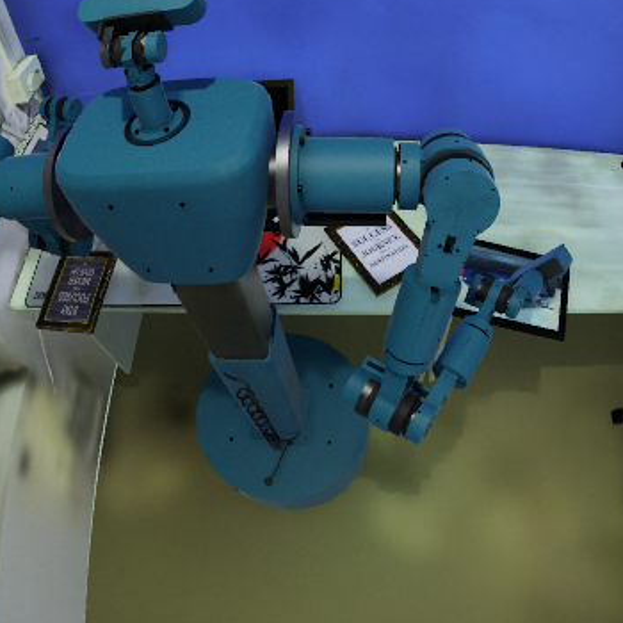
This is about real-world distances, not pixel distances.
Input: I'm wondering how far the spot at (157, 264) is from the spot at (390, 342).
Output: I'd say 35.6 cm.
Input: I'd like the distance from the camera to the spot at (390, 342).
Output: 73.9 cm or so.
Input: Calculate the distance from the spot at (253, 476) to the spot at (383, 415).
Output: ~85.1 cm
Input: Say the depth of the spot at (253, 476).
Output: Estimated at 153.3 cm.
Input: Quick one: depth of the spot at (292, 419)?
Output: It's roughly 144.5 cm from the lens.
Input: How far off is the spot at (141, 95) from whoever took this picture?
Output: Its depth is about 56.3 cm.
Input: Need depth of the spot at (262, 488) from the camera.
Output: 151.2 cm.
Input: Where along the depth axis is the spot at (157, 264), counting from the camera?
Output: It's about 73.8 cm away.
